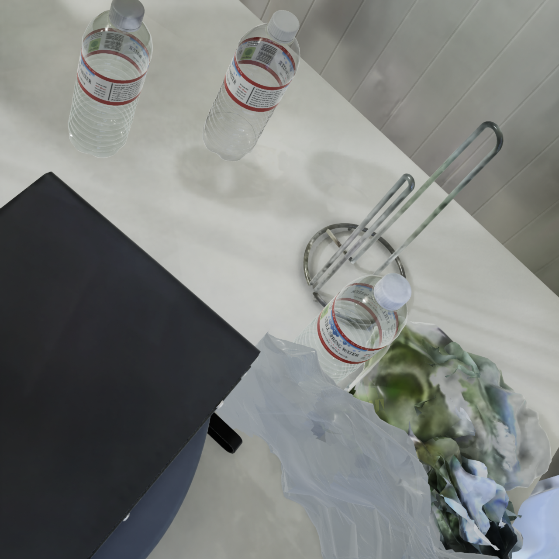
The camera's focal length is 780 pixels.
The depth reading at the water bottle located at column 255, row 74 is 0.752 m.
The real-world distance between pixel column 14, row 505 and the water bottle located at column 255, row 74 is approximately 0.461 m.
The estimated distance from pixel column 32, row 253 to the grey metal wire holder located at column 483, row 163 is 0.370 m.
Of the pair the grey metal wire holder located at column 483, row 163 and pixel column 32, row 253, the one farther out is the grey metal wire holder located at column 483, row 163.
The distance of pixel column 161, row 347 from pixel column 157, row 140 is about 0.383 m.
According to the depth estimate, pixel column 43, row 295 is 0.526 m from the camera.
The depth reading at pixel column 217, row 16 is 0.970 m.
